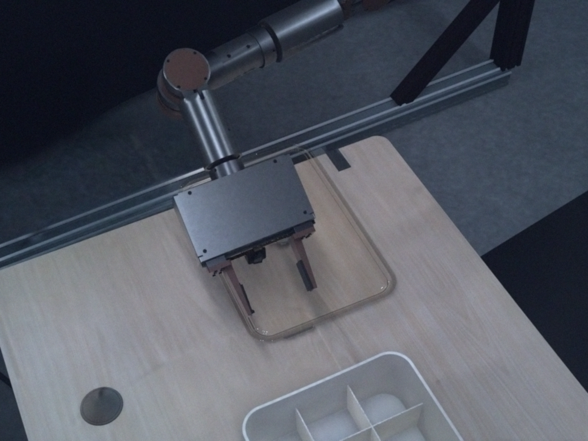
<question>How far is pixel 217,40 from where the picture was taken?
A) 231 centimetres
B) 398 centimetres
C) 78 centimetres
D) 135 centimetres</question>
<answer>A)</answer>
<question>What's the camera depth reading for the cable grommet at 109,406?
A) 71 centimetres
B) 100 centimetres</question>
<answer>B)</answer>
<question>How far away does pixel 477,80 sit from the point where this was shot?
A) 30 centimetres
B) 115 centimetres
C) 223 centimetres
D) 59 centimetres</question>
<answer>C)</answer>
